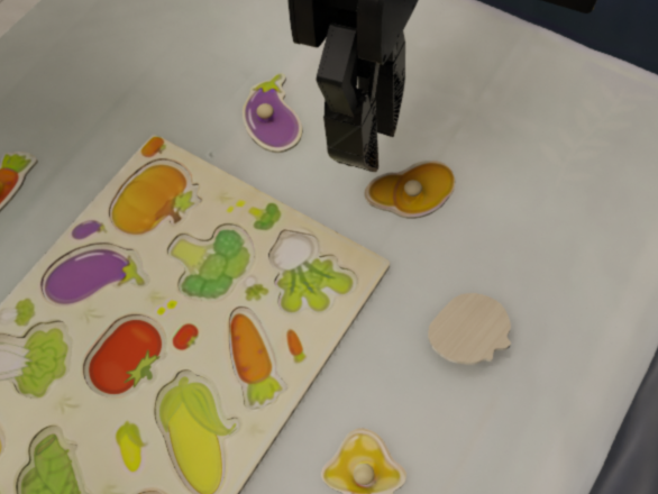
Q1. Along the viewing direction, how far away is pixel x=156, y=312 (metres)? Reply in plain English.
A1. About 0.505 metres from the camera.

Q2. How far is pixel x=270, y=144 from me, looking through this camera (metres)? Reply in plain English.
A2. It's about 0.567 metres away.

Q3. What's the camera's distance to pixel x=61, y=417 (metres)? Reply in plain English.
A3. It's about 0.474 metres away.

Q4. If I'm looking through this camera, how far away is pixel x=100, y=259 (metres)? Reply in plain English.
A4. I'd estimate 0.529 metres.

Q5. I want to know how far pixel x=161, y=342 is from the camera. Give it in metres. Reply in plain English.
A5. It's roughly 0.497 metres from the lens.

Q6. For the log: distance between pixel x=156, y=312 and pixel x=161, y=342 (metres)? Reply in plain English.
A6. approx 0.022 metres

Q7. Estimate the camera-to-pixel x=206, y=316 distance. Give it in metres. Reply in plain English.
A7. Looks like 0.501 metres.

